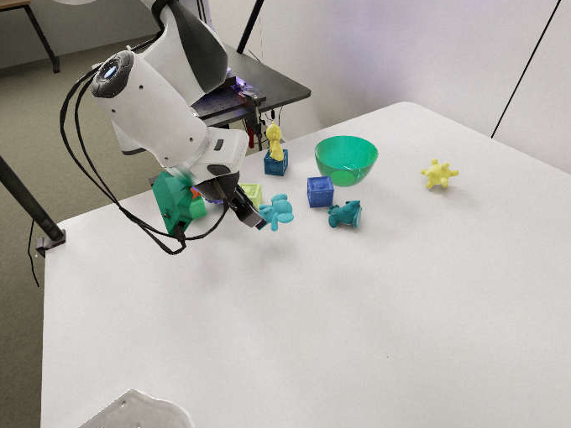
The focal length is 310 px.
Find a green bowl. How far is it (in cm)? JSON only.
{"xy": [331, 158], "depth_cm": 83.6}
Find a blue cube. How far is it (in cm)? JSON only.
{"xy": [323, 188], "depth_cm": 71.8}
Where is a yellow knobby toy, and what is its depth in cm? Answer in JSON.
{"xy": [435, 171], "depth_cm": 72.7}
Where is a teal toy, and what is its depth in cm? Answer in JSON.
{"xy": [353, 210], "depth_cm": 66.5}
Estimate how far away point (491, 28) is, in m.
0.787
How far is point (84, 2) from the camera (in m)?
0.477
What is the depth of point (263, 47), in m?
1.944
